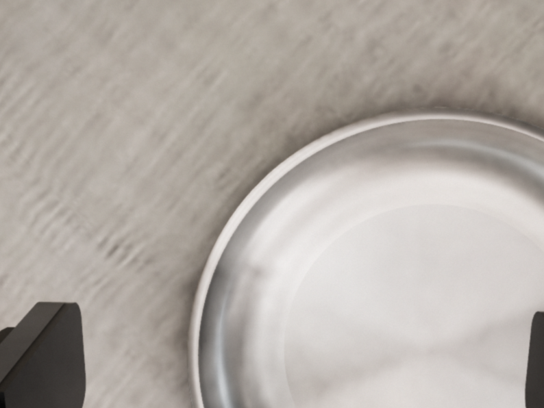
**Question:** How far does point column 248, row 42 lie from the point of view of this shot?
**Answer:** about 23.2 centimeters

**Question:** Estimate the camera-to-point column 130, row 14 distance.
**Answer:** about 23.4 centimeters

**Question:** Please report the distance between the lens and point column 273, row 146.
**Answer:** about 23.1 centimeters

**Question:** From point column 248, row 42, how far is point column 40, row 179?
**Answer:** about 7.4 centimeters

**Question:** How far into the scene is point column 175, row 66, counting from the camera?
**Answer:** about 23.3 centimeters

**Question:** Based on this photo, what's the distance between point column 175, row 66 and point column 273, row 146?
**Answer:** about 3.7 centimeters

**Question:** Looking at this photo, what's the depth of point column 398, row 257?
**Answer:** about 22.8 centimeters

